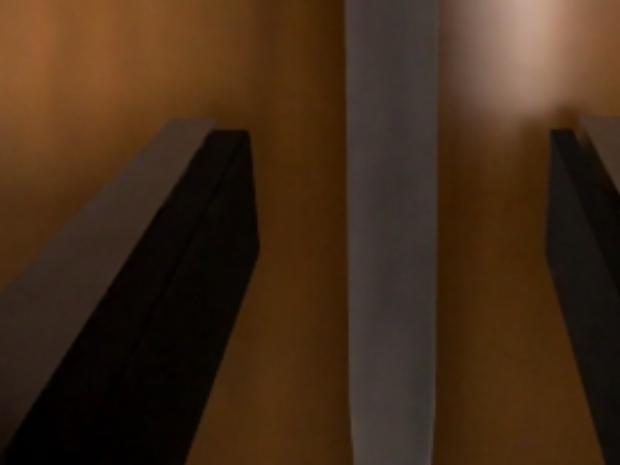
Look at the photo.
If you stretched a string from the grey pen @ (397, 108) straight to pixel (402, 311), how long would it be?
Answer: 0.8 inches
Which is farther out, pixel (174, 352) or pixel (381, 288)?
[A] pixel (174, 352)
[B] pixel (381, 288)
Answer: [B] pixel (381, 288)
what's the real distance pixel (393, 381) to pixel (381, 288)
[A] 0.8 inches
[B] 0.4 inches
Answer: [B] 0.4 inches
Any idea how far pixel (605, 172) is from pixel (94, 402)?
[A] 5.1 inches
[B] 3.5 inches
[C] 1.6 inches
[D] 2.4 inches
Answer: [C] 1.6 inches
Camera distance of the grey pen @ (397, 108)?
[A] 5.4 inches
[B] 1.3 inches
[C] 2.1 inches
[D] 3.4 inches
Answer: [D] 3.4 inches
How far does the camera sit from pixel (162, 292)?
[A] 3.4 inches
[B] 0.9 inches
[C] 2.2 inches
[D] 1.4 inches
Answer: [C] 2.2 inches
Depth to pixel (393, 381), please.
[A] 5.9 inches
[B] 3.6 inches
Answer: [B] 3.6 inches
